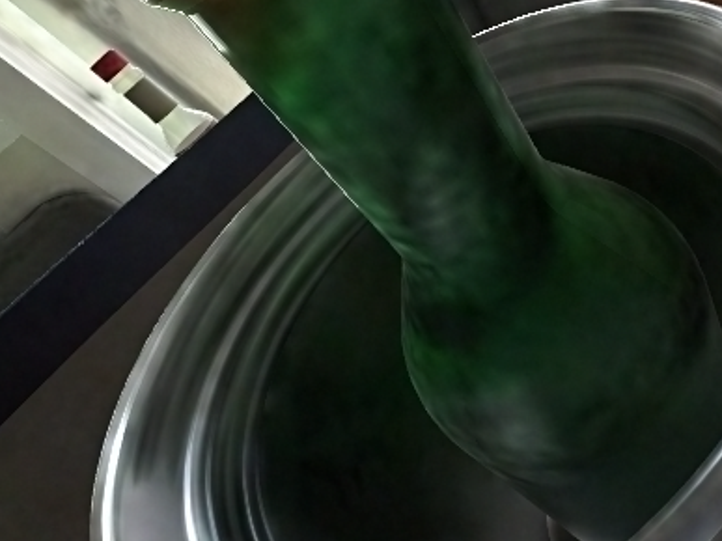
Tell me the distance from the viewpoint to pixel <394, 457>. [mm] 115
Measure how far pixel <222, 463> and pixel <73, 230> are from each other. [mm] 1520
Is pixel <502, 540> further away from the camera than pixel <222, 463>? yes
